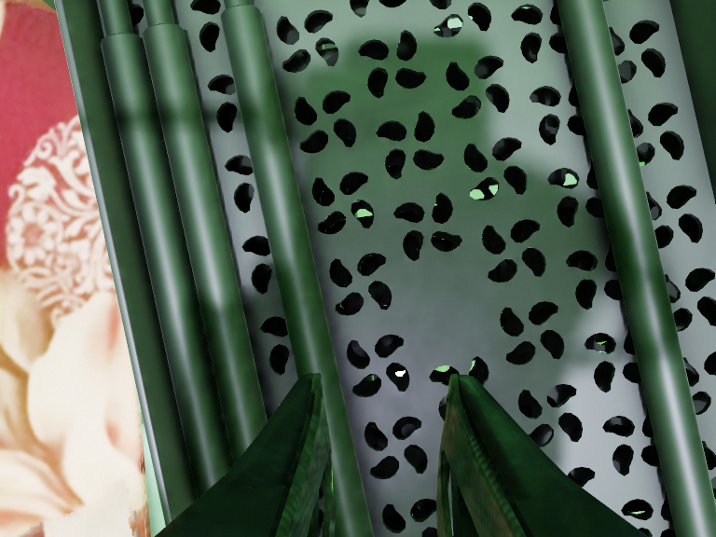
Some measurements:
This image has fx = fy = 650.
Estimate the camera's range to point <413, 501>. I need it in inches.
Around 7.5 in.

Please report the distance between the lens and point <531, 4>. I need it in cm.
Around 19.1 cm.

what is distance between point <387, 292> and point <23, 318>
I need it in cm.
Around 63.5 cm.

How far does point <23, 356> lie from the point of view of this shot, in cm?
Around 73.0 cm.

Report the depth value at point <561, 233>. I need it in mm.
Around 191 mm.

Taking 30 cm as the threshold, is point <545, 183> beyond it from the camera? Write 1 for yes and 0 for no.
0

